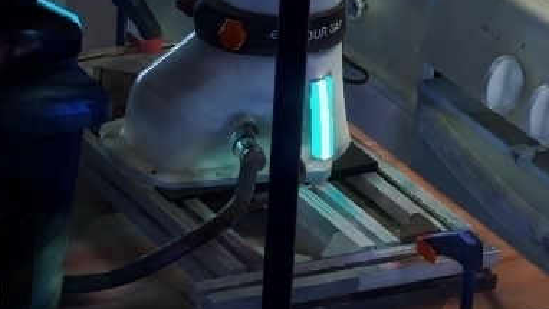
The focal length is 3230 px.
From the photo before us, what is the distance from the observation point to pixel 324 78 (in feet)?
9.082

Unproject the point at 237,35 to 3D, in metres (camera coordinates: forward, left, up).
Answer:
(2.732, 0.031, 0.101)

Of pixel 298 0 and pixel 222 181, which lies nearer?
pixel 298 0

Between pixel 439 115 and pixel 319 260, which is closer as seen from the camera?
pixel 319 260

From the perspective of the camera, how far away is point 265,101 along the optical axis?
2757 millimetres

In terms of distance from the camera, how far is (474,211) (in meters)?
3.179

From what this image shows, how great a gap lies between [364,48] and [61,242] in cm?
93.4

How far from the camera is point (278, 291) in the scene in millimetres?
2571

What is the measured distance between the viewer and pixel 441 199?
2.858m

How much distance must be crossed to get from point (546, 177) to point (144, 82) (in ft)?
1.513

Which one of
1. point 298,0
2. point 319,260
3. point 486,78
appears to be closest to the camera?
point 298,0

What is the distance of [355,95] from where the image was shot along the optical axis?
11.423ft

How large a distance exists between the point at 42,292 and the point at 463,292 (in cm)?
33.9

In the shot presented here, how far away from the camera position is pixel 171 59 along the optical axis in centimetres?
279.0

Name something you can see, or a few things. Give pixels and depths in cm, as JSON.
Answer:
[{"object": "stove knob", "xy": [510, 69], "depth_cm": 307.4}, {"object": "dark curved tube", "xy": [111, 282], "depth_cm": 261.5}]

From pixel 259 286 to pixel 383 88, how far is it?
0.863 meters

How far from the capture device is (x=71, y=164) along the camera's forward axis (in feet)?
8.358

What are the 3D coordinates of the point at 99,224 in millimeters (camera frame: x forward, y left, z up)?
(2772, 150, -60)
